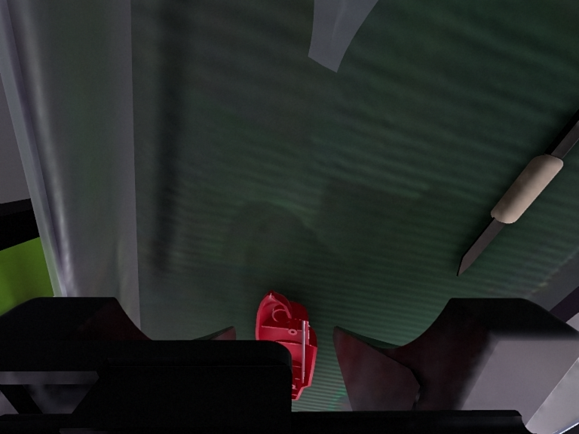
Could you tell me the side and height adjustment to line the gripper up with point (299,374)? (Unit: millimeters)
Right by 12 mm, then down by 57 mm

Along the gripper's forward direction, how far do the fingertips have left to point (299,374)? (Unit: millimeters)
~6 mm

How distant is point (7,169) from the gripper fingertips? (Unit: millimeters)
~263 mm

